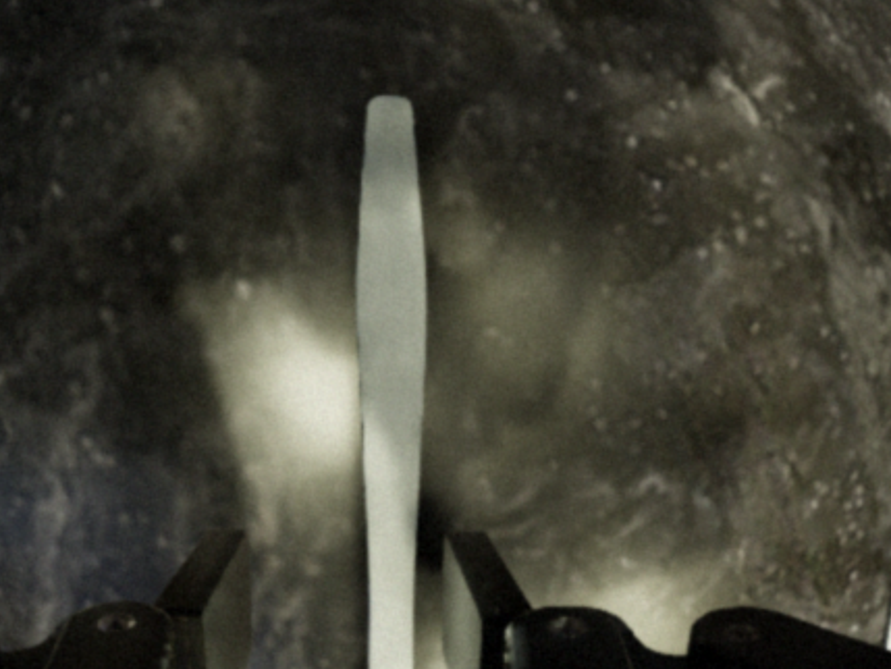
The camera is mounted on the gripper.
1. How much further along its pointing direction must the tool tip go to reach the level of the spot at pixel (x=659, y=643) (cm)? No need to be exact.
approximately 1 centimetre
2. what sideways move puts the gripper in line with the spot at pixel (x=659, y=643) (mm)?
62 millimetres to the right
